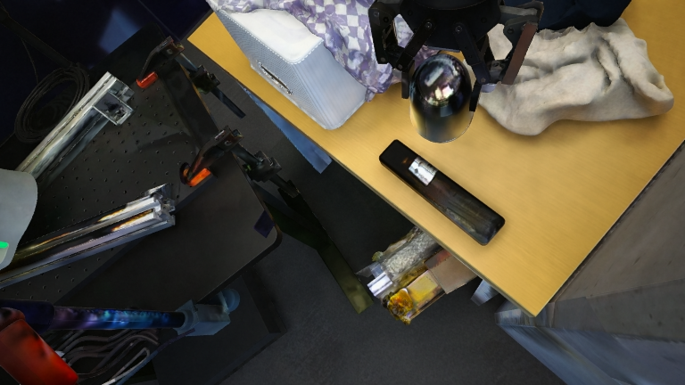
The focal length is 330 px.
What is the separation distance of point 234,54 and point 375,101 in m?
0.370

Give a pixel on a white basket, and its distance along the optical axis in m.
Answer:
(280, 52), 0.464 m

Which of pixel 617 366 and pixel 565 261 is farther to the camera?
pixel 565 261

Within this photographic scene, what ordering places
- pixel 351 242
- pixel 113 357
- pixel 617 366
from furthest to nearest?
1. pixel 351 242
2. pixel 113 357
3. pixel 617 366

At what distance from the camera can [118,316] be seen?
0.329m

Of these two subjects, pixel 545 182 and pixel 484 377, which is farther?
pixel 484 377

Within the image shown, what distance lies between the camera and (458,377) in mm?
1025

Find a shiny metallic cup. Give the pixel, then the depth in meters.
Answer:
(435,91), 0.328 meters

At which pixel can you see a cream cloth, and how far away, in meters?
(581, 82), 0.424 meters

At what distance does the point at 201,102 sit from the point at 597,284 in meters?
0.596

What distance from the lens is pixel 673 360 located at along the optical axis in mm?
215

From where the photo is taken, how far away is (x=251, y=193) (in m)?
0.473

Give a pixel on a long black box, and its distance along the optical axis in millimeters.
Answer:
(412,168), 487 millimeters

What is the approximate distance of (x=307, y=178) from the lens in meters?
1.442

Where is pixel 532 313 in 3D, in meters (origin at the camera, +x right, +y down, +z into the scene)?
(0.231, 0.147, 0.405)

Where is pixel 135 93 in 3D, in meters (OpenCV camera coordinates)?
(-0.384, -0.184, 0.615)

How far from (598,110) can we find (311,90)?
1.284ft

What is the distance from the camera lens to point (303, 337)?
1.211 metres

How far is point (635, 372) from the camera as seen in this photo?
1.011ft

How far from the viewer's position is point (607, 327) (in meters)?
0.269

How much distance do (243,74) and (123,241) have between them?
40.8 cm
